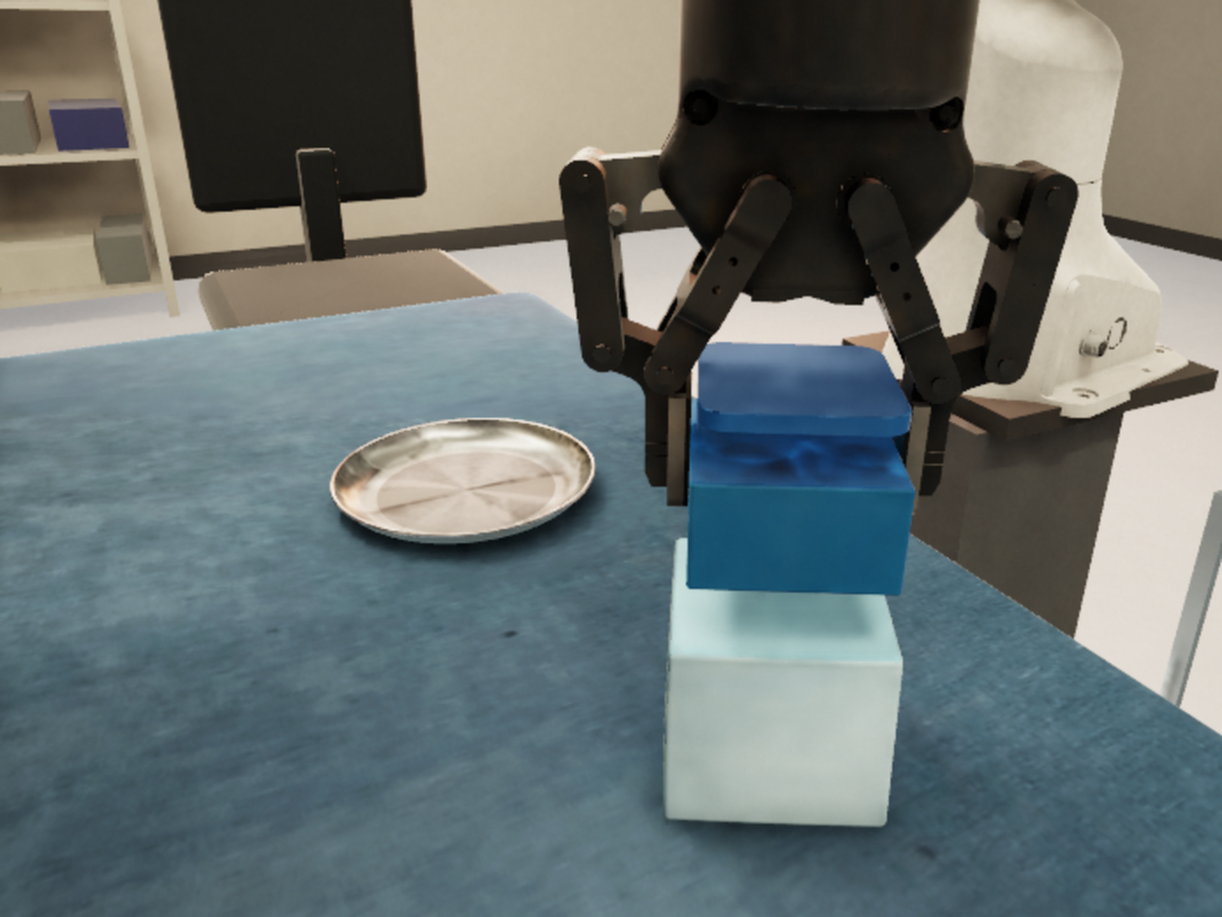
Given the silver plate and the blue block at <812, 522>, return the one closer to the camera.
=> The blue block is closer to the camera.
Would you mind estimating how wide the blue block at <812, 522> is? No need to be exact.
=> About 6 cm across.
